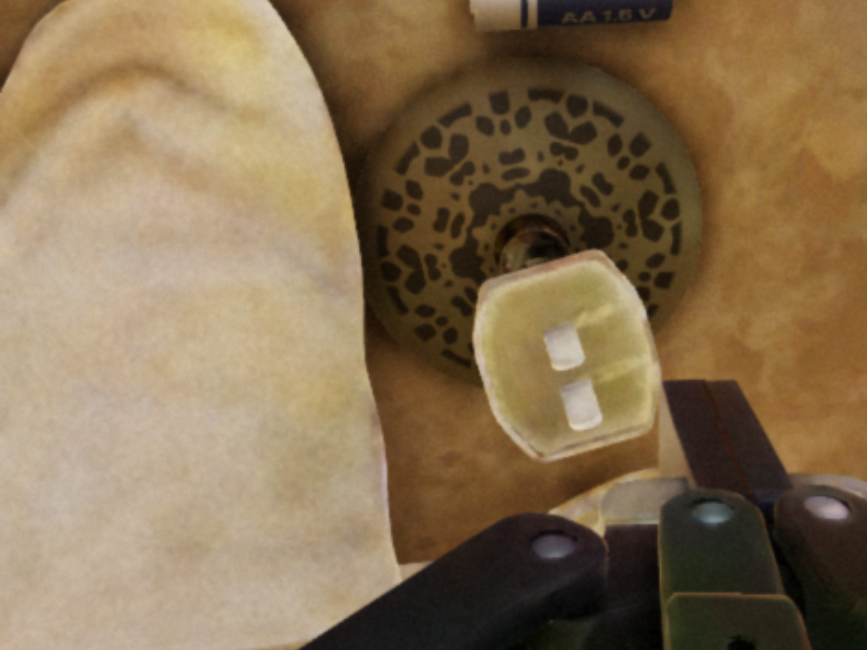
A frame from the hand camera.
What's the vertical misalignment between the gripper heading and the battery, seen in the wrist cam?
up: 5.6 cm

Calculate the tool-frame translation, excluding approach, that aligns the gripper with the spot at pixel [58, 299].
left: 13.4 cm, then down: 1.0 cm

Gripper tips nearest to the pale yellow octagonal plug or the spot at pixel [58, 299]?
the pale yellow octagonal plug

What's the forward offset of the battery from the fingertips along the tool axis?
about 12.5 cm

